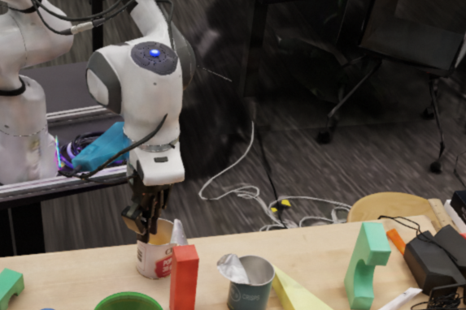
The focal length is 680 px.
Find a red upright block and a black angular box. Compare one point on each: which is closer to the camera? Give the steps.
Red upright block: at (184, 256), depth ≈ 110.4 cm
Black angular box: at (429, 277), depth ≈ 126.9 cm
Comparison: 110.4 < 126.9
Closer: red upright block
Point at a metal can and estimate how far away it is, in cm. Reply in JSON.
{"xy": [258, 275], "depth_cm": 123.8}
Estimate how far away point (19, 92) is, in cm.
138.8
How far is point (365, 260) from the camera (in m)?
1.177
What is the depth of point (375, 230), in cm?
119.2
